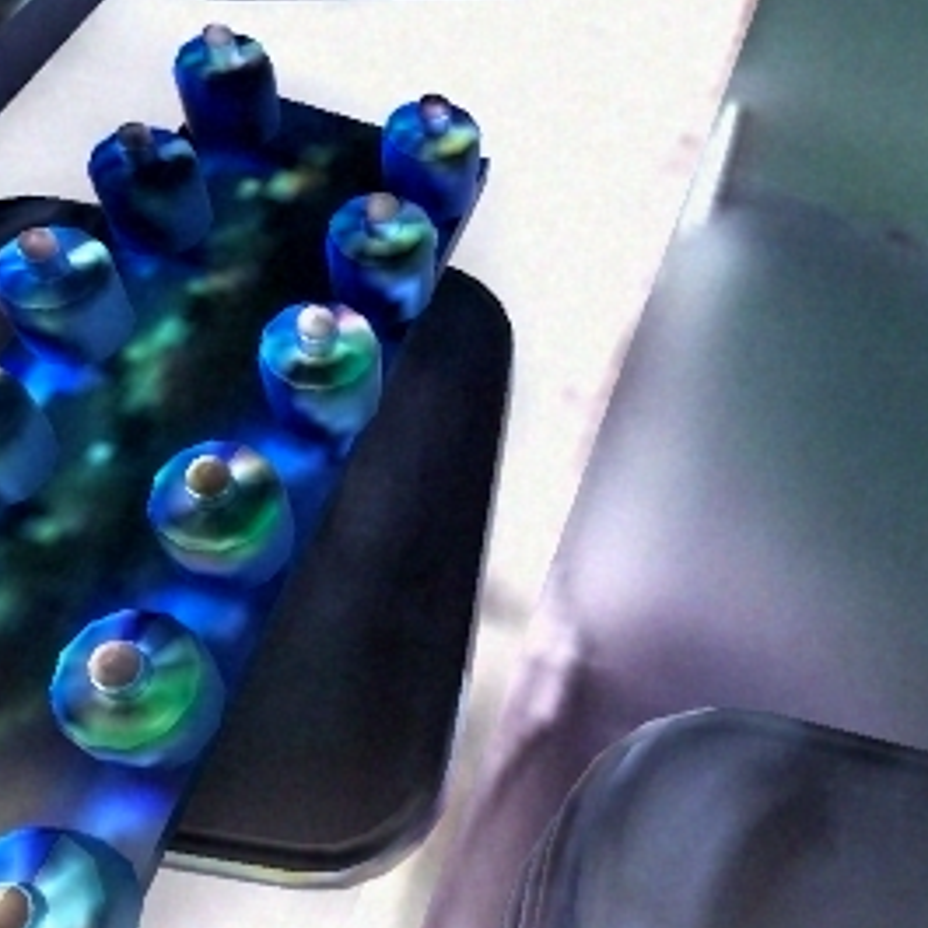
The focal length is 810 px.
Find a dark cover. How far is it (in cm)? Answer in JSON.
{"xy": [358, 712], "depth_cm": 12.1}
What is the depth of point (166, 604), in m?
0.120
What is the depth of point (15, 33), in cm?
19.1
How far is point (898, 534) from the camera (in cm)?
16.5
